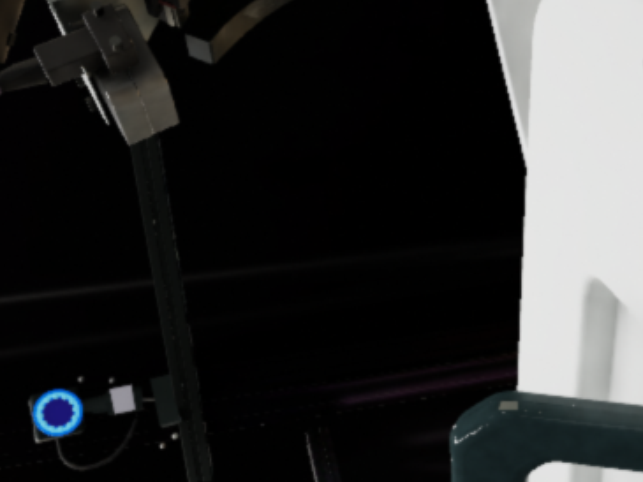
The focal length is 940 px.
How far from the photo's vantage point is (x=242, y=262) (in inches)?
70.87

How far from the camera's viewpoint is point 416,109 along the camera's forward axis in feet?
5.70

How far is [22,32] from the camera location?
1.62 metres

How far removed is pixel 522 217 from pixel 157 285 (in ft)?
2.41

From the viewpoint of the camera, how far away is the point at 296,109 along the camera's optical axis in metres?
1.72

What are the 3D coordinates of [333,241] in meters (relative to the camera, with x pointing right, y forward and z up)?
(0.026, 1.802, -0.002)

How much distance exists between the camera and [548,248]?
0.20 m

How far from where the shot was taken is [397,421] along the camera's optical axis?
6.567ft

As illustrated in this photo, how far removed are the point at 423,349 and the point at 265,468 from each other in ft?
1.68

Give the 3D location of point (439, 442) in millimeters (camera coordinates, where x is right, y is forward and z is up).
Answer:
(255, 2012, -435)

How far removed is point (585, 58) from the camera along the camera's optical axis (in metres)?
0.17

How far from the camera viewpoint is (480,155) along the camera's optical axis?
5.856 ft

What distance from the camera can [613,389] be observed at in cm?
20.2

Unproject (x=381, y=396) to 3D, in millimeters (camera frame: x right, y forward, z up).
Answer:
(108, 1669, -276)

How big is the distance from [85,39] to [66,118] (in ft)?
4.48

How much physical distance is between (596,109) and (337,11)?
1544 millimetres

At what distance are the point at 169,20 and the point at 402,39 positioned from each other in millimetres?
1320
